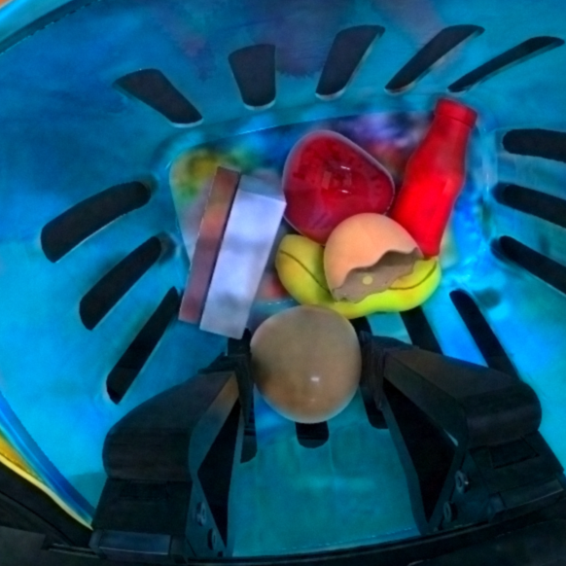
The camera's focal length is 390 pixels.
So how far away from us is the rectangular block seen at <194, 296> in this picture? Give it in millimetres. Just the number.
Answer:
178
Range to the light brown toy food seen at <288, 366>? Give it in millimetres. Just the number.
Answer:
122
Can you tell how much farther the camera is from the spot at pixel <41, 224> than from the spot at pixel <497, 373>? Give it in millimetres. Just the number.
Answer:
23
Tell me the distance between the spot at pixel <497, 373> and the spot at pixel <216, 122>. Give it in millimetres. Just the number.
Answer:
155
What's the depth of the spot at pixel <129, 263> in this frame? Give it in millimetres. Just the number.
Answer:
206
